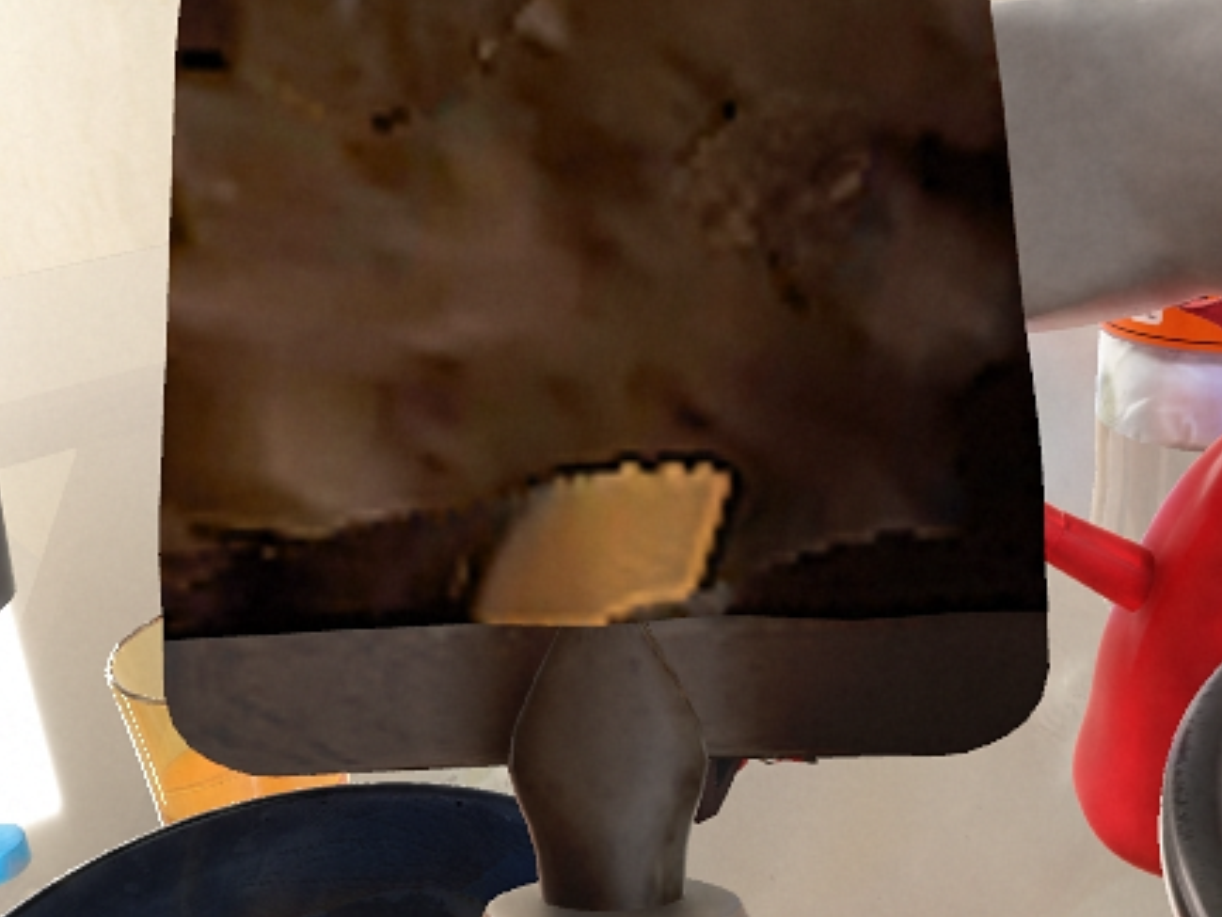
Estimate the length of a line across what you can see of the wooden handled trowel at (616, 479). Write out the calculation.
Real size ≈ 5.9 cm
Opposite edges: (160, 479), (1044, 479)
Size in pixels = 1044 - 160 = 884 px
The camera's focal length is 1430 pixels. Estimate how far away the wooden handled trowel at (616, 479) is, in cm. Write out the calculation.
Depth = focal length * real size / size in pixels = 1430 * 5.9 / 884 = 9.5 cm
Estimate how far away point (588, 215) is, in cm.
10.3
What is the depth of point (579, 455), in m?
0.101
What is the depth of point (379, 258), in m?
0.101
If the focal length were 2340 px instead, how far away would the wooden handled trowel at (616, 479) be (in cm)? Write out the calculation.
Depth = focal length * real size / size in pixels = 2340 * 5.9 / 884 = 15.6 cm
